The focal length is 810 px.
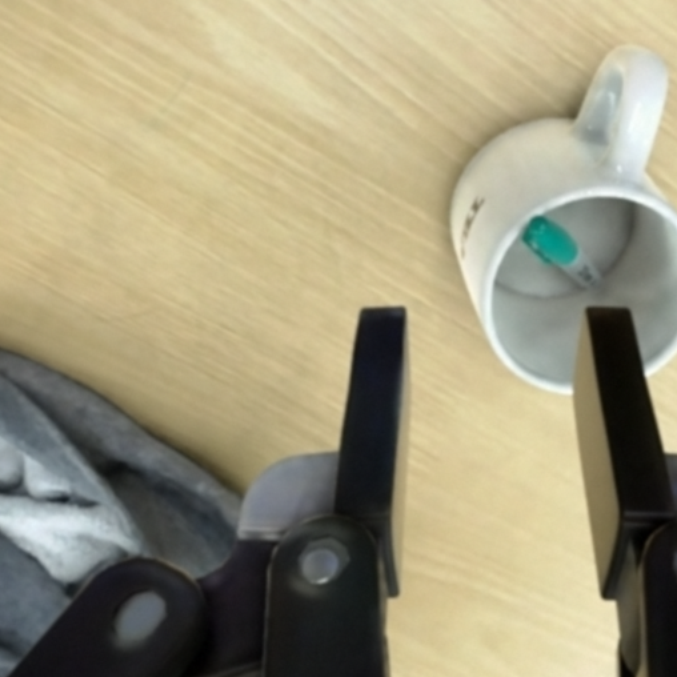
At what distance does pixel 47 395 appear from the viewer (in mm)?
437

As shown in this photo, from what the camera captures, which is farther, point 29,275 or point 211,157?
point 29,275

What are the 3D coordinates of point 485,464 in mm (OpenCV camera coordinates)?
(84, 71, 462)

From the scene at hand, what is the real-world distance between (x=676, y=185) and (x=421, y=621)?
0.305 metres

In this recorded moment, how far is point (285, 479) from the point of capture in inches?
4.25

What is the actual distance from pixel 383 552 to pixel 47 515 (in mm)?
391

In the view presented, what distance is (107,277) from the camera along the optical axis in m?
0.425

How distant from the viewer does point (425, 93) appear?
14.64 inches

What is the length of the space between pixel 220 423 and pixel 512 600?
210mm

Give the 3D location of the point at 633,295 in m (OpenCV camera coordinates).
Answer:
(0.137, -0.020, 0.362)

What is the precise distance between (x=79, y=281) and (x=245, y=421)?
112mm

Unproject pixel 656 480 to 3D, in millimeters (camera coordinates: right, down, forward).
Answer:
(39, 17, 98)

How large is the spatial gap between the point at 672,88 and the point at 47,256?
1.039 ft

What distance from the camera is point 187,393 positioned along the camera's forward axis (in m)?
0.453

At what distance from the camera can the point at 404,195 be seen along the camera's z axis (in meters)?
0.395

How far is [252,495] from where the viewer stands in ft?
0.350

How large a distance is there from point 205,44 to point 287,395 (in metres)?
0.185

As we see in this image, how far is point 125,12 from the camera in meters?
0.366

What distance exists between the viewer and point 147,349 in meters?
0.442
